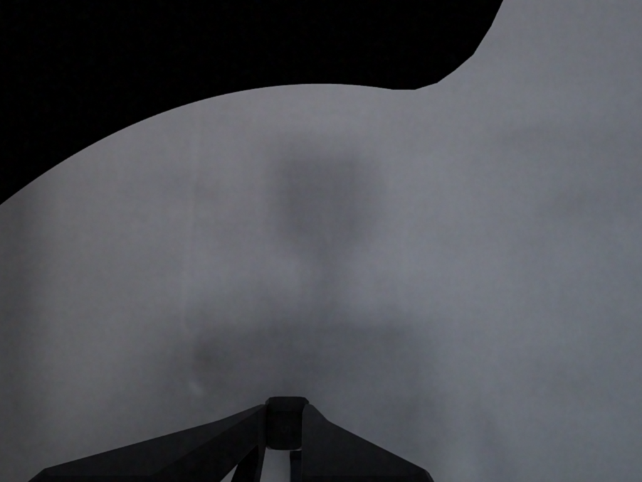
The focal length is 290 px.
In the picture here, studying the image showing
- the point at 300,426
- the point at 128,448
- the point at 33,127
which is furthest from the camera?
the point at 300,426

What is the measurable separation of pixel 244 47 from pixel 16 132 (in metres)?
0.01

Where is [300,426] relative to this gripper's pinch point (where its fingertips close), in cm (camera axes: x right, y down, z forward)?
(0.6, -0.1, -0.4)

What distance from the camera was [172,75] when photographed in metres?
0.02

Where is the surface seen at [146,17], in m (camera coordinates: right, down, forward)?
(-0.012, -0.015, 0.019)

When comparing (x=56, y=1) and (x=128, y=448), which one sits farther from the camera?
(x=128, y=448)

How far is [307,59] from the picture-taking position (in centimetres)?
1.7

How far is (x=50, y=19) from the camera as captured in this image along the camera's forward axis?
1.9 cm

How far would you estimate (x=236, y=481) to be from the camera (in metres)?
0.09

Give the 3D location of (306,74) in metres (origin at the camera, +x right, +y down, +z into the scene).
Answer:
(-0.001, -0.009, 0.016)

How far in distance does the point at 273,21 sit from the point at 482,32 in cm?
1.3

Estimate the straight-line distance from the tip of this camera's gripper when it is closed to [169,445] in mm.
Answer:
64

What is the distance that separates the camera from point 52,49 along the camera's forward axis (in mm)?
17

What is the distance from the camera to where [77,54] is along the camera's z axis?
17 mm

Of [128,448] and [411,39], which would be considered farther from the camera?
[128,448]

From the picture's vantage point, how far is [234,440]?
2.84 inches

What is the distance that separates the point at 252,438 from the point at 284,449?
2.5 centimetres

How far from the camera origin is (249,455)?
0.09m

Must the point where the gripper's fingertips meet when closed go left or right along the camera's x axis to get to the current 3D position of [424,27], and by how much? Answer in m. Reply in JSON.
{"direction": "right", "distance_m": 0.019}

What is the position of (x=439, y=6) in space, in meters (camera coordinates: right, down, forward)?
(0.007, -0.014, 0.017)

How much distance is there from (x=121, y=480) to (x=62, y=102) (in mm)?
49

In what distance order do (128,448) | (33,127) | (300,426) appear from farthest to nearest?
(300,426)
(128,448)
(33,127)

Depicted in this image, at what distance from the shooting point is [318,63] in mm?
17

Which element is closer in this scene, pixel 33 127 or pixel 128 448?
pixel 33 127
